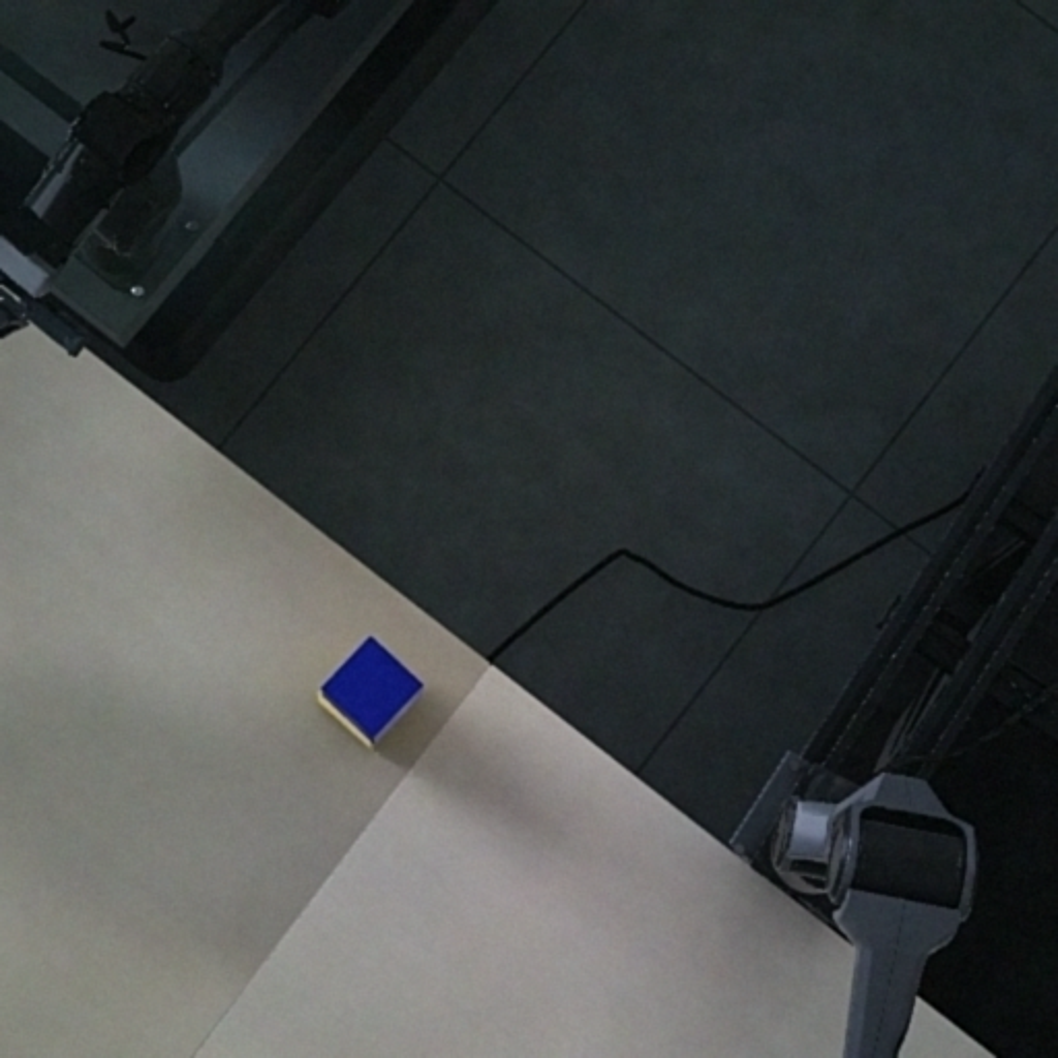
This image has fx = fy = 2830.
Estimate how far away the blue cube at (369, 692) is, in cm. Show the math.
True span ≈ 6.5 cm
Edge pixels: (345, 718), (398, 661)
Span in the image = √((398 - 345)² + (718 - 661)²) = 78 px
Depth = focal length × true span / span in the image = 2830 × 6.5 / 78 = 235.8 cm
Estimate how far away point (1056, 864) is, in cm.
299.2
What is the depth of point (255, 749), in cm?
241.8
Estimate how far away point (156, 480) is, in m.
2.45
